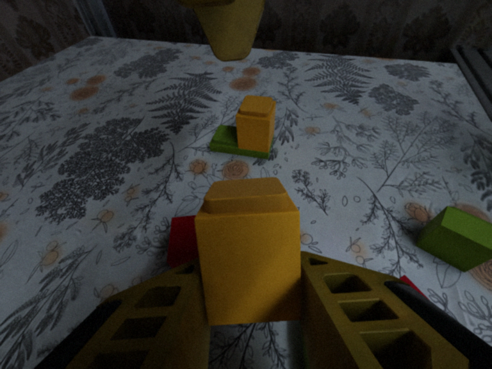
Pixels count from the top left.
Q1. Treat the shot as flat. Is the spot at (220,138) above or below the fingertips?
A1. The spot at (220,138) appears above the fingertips in the shot.

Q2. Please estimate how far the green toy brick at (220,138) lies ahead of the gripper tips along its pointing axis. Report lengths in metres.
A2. To be level with the green toy brick at (220,138), the gripper must still advance 0.17 m.

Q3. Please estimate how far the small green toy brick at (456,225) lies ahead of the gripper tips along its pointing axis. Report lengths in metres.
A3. To be level with the small green toy brick at (456,225), the gripper must still advance 0.05 m.

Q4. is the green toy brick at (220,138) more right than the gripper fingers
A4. No.

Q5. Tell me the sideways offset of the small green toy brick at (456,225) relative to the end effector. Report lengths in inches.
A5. The left/right gap between the gripper fingers and the small green toy brick at (456,225) measures 5 in to the right.

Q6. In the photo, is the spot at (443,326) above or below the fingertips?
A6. The spot at (443,326) appears below the fingertips in the photo.

